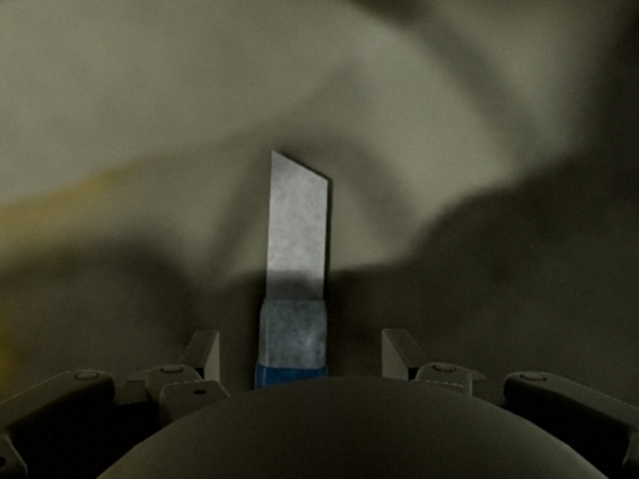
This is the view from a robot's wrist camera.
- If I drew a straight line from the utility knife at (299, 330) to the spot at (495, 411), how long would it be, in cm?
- Roughly 13.9 centimetres.
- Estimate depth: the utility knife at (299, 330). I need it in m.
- Close to 0.202 metres.
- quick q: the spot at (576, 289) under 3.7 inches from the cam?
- no
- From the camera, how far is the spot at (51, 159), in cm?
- About 19.8 centimetres.
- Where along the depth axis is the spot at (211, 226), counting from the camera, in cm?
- 20.4 centimetres from the camera.
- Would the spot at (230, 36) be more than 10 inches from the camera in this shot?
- no
